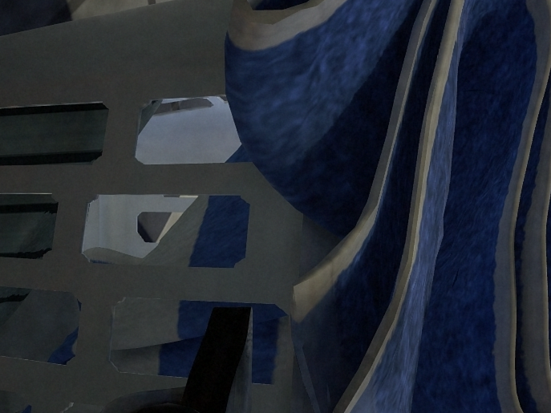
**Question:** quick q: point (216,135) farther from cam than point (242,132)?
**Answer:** yes

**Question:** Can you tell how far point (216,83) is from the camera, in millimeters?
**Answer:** about 275 millimeters

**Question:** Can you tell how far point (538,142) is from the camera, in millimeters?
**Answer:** about 244 millimeters

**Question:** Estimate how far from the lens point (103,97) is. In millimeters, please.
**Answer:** about 294 millimeters

